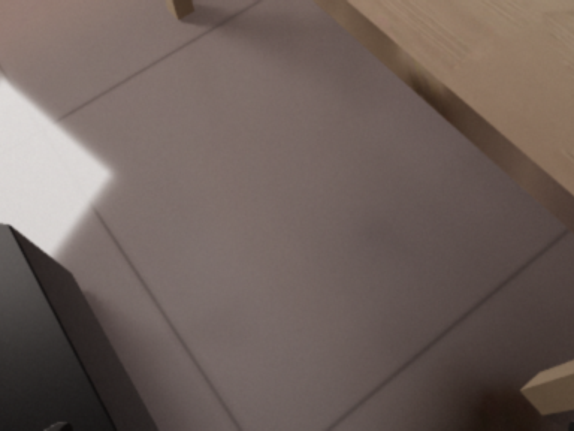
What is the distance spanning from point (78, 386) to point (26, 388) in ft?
0.208

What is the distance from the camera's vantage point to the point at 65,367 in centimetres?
61.6

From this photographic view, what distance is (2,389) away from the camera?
607mm

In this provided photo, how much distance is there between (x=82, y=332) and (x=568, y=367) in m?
0.661

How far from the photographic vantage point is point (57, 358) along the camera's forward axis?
0.621 meters

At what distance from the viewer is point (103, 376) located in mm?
675

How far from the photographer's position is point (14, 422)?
0.592 m

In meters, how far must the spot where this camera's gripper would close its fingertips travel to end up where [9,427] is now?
0.615

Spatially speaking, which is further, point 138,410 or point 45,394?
point 138,410

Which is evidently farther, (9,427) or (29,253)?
(29,253)

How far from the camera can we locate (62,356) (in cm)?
62.2

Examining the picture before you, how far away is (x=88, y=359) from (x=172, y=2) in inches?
31.69

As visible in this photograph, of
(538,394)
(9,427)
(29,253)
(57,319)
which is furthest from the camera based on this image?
(538,394)

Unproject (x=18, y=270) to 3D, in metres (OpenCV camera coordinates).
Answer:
(-0.352, 0.072, 0.671)

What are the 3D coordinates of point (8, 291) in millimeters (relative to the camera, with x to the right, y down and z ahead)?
(-360, 97, 659)

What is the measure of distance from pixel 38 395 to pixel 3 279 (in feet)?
0.534

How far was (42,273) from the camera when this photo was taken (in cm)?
70.5

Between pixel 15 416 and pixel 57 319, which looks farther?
pixel 57 319

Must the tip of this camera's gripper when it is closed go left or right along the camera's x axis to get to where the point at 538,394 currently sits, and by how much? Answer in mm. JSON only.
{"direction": "right", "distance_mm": 362}

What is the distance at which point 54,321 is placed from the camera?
2.102 feet

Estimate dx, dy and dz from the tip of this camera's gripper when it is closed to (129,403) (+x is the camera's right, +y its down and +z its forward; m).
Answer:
(-0.224, 0.212, 0.605)

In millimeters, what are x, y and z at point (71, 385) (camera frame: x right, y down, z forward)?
(-256, 201, 607)

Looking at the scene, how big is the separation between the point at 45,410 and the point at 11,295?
15.6 centimetres

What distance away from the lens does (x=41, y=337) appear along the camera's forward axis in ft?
2.075

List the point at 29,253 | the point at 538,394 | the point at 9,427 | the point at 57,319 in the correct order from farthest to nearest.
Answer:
1. the point at 538,394
2. the point at 29,253
3. the point at 57,319
4. the point at 9,427

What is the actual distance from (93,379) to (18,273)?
6.92 inches
